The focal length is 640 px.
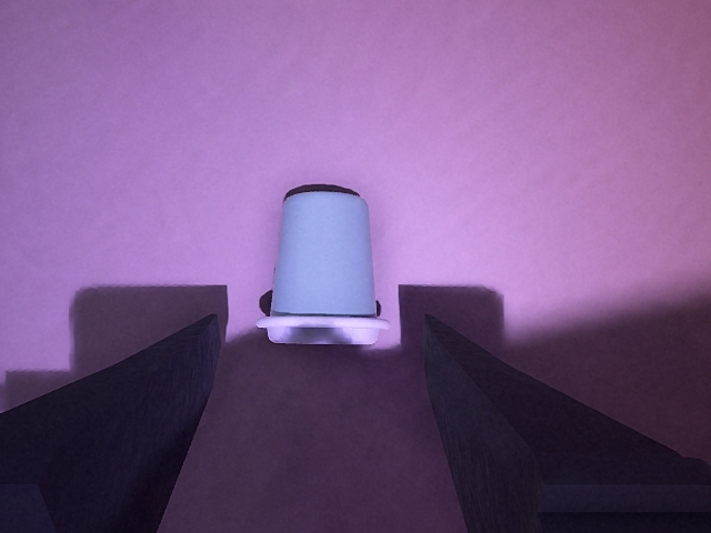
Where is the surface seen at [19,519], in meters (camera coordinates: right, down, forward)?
(-0.050, 0.037, 0.094)

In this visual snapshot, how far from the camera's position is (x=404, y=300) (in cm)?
20.2

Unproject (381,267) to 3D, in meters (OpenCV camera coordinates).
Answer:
(0.008, 0.000, 0.201)

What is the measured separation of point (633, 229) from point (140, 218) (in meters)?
0.155

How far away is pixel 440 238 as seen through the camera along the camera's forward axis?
0.657 feet

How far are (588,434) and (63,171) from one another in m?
0.170

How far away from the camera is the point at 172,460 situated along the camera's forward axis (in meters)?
0.140

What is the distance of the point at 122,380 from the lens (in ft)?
0.403

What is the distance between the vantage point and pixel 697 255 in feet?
0.660

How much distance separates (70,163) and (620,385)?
0.614 ft

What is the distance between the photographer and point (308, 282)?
170 millimetres

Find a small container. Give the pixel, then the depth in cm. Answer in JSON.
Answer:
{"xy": [328, 255], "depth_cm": 17.1}

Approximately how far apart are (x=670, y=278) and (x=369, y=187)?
99 mm

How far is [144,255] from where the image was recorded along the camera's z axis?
0.200 m

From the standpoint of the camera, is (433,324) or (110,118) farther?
(110,118)

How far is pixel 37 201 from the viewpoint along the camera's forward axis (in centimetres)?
19.9

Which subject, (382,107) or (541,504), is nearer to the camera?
(541,504)
